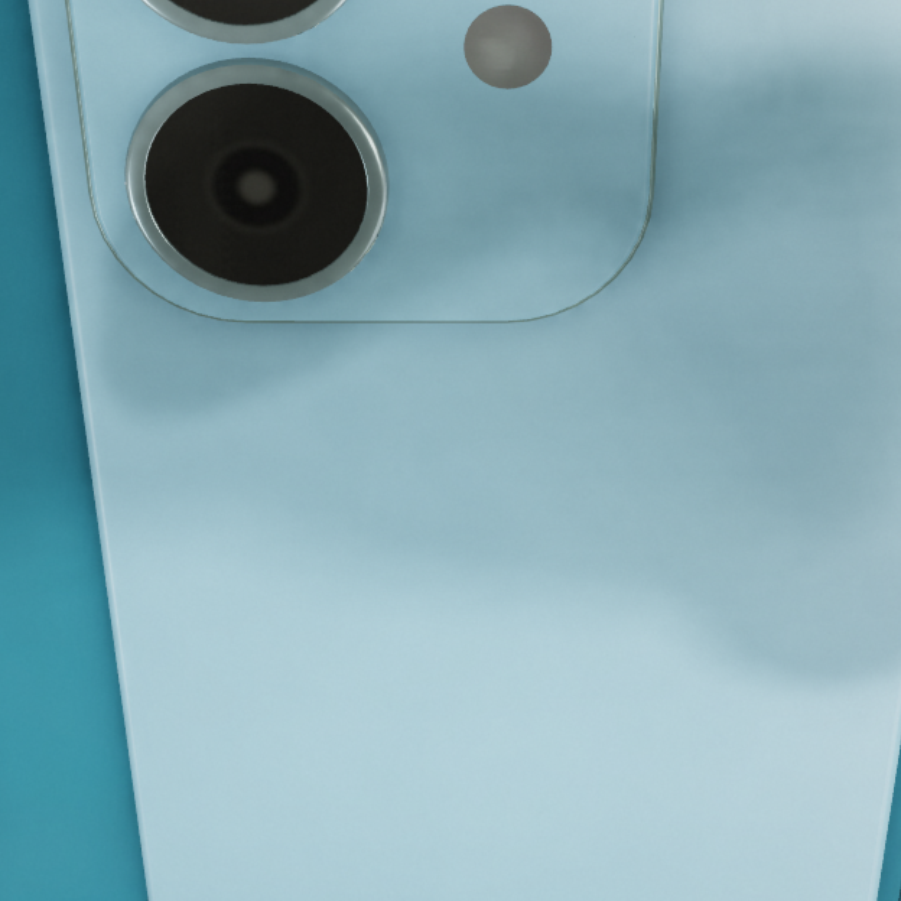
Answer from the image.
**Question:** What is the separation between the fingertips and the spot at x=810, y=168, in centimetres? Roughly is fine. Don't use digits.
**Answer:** four centimetres

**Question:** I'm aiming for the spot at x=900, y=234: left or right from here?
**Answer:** right

